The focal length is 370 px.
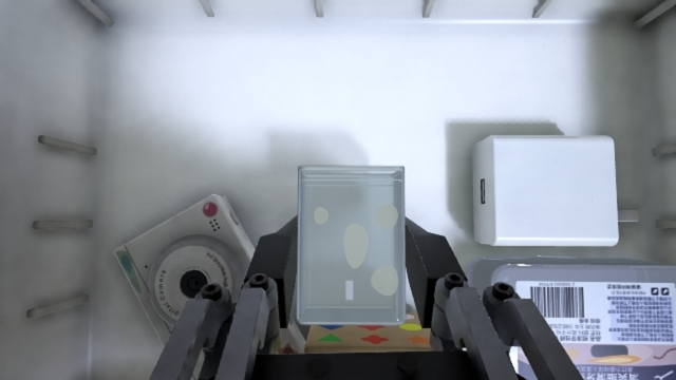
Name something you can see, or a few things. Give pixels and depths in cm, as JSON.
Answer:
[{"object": "translucent container", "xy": [334, 278], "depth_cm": 15.1}, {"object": "white charger plug", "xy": [567, 200], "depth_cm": 17.3}]

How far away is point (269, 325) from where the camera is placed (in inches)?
4.36

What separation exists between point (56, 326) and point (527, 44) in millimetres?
283

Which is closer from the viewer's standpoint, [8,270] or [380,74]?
[8,270]

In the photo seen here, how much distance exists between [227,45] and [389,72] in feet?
0.30

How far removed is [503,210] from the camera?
173 mm

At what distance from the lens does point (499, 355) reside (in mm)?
78

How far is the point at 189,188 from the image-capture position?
20.4 cm

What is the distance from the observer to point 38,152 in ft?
0.56

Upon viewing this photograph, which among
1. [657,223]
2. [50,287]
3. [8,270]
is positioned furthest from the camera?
[657,223]

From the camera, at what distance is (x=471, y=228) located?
0.20 m

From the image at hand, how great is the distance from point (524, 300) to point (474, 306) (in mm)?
13

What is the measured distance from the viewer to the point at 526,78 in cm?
20.7

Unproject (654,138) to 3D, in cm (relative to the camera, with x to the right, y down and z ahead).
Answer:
(16.9, -2.7, 20.1)

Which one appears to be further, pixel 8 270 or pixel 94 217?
pixel 94 217

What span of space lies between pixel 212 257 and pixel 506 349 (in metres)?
0.13

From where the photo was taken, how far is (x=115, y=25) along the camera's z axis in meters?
0.21

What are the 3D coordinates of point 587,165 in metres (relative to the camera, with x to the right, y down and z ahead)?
(0.116, -0.012, 0.174)
